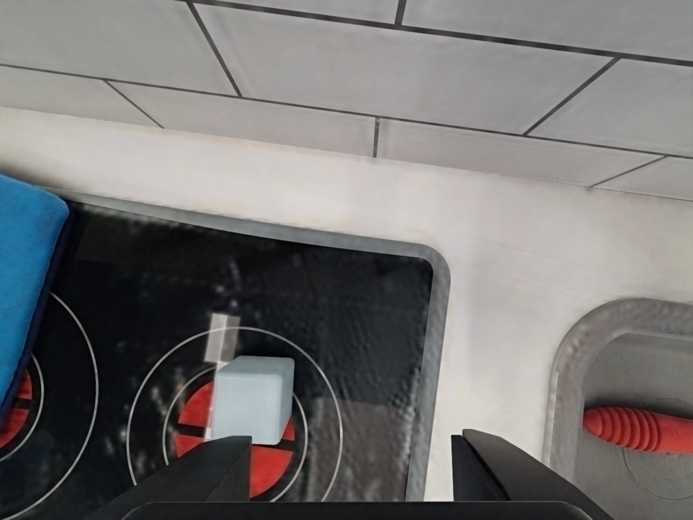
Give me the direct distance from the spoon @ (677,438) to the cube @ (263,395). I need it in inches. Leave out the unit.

9.4

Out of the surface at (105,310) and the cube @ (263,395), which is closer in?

cube @ (263,395)

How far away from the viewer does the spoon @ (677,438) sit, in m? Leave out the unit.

0.177

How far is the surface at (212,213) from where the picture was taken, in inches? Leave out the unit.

5.5

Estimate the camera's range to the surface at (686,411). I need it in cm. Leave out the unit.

19.5

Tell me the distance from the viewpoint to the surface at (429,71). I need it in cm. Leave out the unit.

8.1

